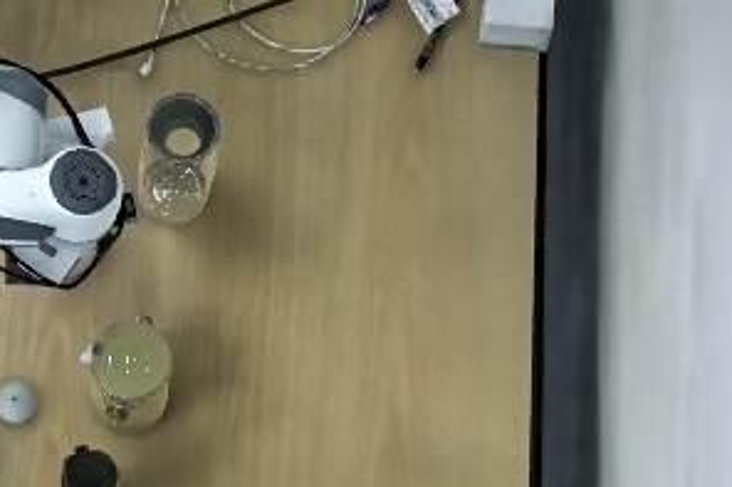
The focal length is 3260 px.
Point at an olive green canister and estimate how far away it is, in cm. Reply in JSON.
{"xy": [134, 354], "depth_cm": 367.7}
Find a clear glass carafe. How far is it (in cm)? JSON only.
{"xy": [176, 181], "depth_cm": 372.6}
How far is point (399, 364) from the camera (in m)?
3.871
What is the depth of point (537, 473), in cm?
452.9
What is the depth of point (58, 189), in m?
3.323
